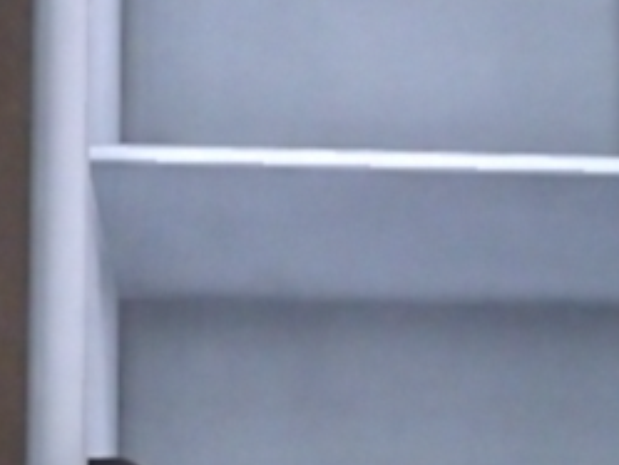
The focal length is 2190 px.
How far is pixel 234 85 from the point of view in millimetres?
182

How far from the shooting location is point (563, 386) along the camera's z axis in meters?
0.18

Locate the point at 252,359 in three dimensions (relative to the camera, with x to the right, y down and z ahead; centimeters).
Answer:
(-0.5, 1.0, 17.8)

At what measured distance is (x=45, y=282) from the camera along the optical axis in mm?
102

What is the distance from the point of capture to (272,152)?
12.8 centimetres

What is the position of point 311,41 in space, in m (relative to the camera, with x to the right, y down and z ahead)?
(0.000, -0.016, 0.184)

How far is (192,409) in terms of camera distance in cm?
17.7

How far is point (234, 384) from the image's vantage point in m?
0.18

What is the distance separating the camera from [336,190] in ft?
0.44

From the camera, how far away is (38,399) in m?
0.10

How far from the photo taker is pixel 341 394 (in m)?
0.18
